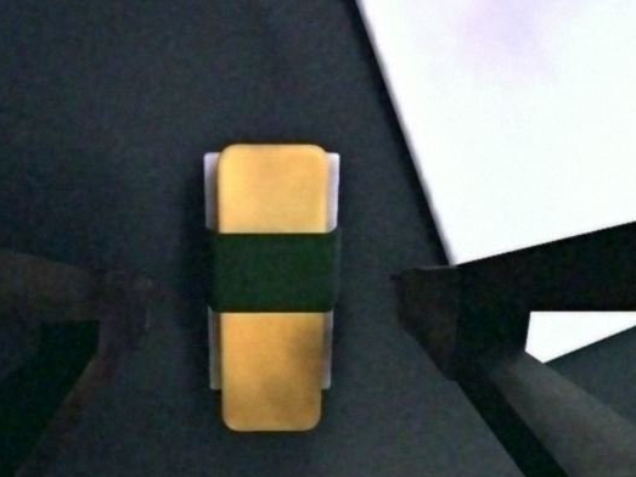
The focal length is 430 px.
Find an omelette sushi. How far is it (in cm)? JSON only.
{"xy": [285, 344], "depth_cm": 11.6}
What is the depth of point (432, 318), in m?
0.096
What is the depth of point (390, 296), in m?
0.146
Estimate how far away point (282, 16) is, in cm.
12.6
